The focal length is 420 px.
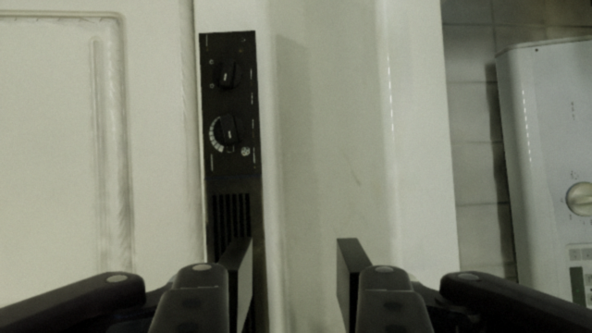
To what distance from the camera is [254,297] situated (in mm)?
361

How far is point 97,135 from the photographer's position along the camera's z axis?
36.7 centimetres

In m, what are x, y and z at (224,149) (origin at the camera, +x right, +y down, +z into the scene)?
(-0.064, -0.015, 0.370)

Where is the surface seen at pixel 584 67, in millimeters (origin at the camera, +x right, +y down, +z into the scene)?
(466, -161, 676)

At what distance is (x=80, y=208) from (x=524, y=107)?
662 millimetres

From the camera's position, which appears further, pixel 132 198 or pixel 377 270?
pixel 132 198

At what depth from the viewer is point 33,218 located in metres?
0.353

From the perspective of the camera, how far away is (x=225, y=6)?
1.254 ft

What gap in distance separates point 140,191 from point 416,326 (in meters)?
0.344

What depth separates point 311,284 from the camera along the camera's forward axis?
0.321 m

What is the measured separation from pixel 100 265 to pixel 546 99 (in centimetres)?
68.8

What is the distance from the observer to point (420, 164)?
0.792 ft

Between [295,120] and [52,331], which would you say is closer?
[52,331]

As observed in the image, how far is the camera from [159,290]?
0.335 feet

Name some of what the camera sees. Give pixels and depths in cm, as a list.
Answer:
- range hood light knob [230, 79]: 36.6 cm
- range hood fan knob [225, 126]: 36.1 cm

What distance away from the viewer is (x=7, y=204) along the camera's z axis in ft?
1.151

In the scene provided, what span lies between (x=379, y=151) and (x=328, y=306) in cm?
12.4
